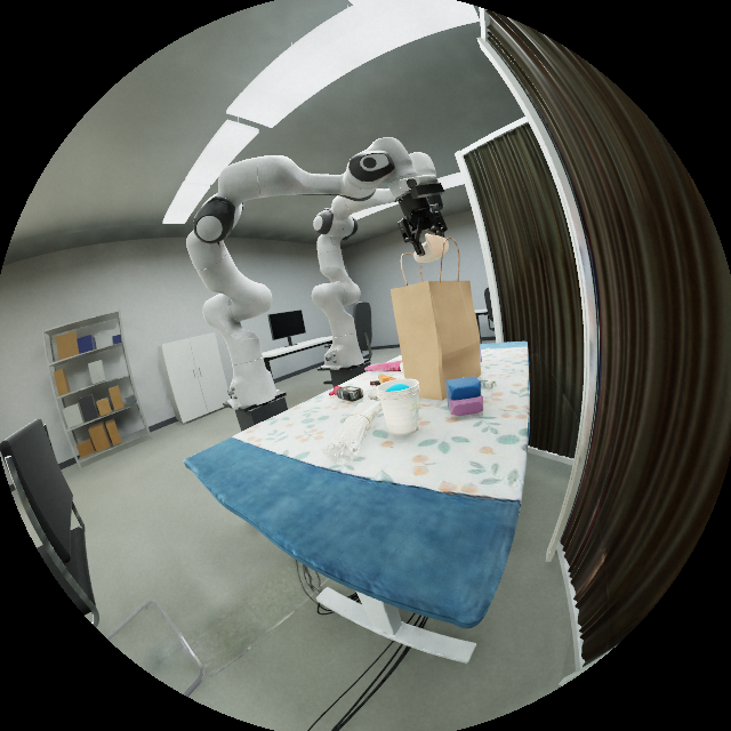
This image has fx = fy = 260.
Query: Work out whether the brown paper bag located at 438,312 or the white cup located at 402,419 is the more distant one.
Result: the brown paper bag
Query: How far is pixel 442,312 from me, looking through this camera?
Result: 55.0 centimetres
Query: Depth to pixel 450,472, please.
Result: 30.2 centimetres
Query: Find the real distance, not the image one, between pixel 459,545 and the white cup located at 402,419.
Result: 24.8 centimetres
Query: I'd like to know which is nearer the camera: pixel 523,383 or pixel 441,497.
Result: pixel 441,497
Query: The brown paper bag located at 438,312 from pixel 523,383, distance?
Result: 27.3 centimetres
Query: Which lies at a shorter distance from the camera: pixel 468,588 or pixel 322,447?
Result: pixel 468,588
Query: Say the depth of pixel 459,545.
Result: 18.6 centimetres
